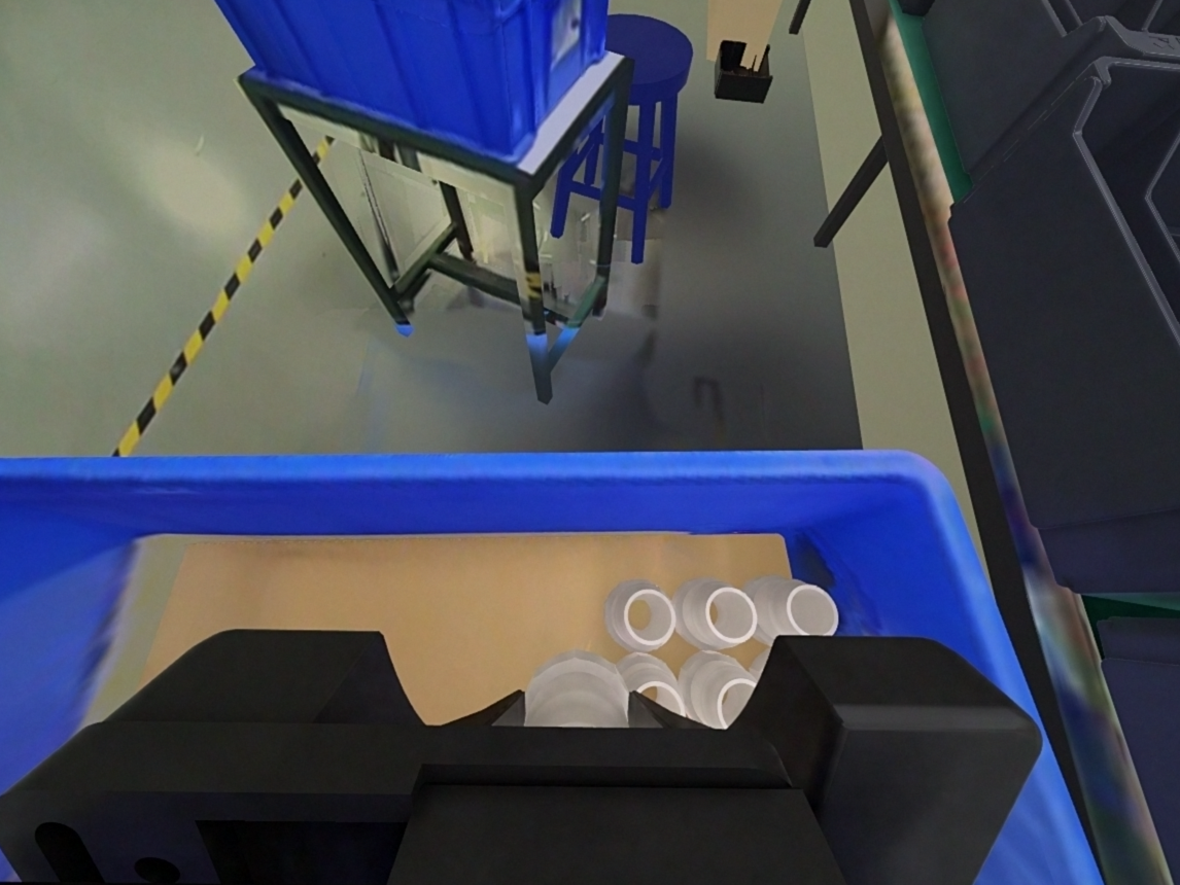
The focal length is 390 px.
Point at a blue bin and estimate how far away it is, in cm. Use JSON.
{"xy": [340, 33], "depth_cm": 47.6}
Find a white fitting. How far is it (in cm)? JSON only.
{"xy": [727, 600], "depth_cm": 24.5}
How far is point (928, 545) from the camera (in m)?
0.18
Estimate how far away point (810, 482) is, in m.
0.18
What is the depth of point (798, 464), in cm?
18.5
